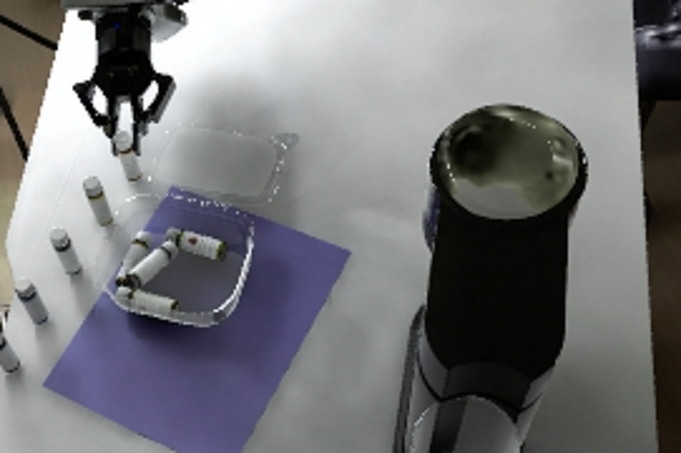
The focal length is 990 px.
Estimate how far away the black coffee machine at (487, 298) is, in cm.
82.5
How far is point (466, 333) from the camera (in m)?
0.84
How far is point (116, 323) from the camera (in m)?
1.22
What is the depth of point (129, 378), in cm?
118.5
